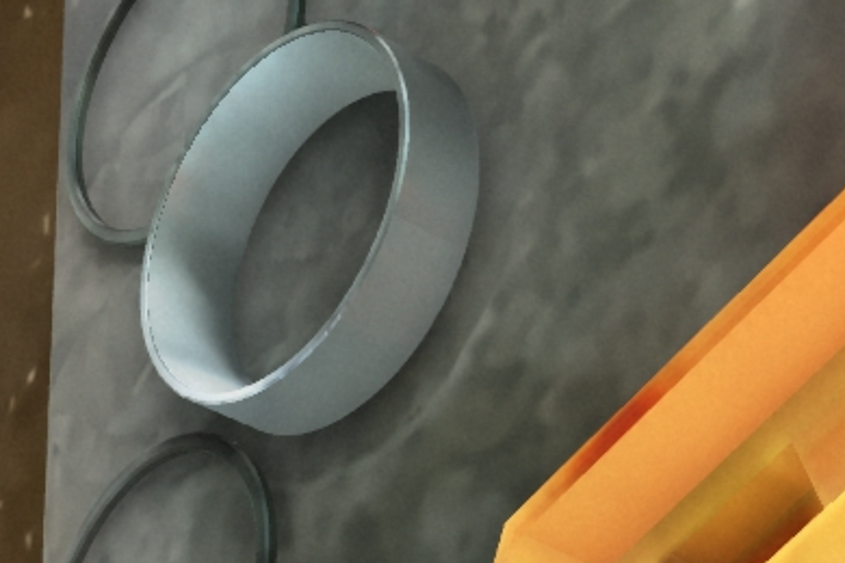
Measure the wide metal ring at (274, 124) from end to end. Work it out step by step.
Physical span ~ 7.9 cm
Edge pixels: (218, 413), (402, 45)
Span in pixels = sqrt((402 - 218)**2 + (413 - 45)**2) = 411 px
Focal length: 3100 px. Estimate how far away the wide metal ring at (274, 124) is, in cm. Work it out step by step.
Depth = focal length * physical span / span in pixels = 3100 * 7.9 / 411 = 59.6 cm
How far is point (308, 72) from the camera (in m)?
0.63
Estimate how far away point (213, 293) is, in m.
0.64
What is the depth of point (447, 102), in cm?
59.5
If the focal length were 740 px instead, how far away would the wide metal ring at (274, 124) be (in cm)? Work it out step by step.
Depth = focal length * physical span / span in pixels = 740 * 7.9 / 411 = 14.2 cm
